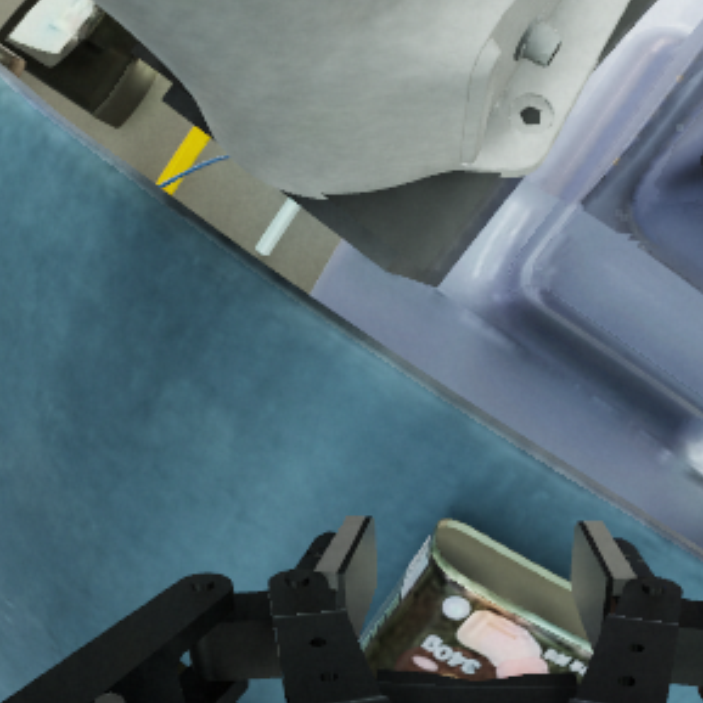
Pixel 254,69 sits 126 millimetres from the camera.
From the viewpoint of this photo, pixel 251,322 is 250 millimetres away.
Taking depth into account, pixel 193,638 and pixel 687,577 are 227 millimetres apart.
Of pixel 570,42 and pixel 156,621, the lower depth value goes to pixel 156,621.
